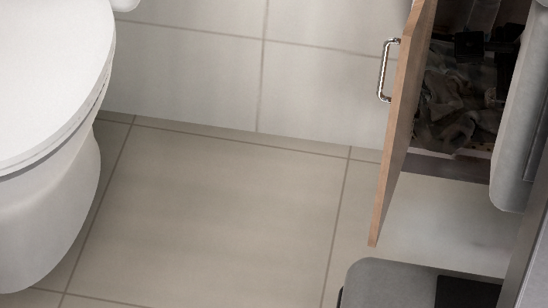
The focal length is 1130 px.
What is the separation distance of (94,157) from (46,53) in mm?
424

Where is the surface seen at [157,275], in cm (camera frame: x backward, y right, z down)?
(-194.2, -20.1, 21.0)

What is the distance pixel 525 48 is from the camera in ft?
3.785

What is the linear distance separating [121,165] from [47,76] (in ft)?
1.649

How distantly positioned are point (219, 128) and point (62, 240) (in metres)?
0.419

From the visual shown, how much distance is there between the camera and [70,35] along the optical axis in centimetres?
171.6

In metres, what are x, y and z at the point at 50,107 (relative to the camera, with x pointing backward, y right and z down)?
(-1.599, -0.318, -0.067)

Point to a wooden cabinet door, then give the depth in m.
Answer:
(417, 26), 1.377 m

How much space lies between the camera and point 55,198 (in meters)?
1.879

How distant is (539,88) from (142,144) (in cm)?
114.8

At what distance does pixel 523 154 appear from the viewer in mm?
1218

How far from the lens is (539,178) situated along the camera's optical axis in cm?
115.3

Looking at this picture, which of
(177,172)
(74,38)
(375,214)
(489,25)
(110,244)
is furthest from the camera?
(177,172)

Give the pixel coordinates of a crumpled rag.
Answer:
(440,82)

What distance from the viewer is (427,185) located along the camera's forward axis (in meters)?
2.129

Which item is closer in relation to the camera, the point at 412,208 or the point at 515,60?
the point at 515,60

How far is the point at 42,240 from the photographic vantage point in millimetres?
1890

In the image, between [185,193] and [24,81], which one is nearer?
[24,81]

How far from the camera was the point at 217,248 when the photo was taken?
1.992 m
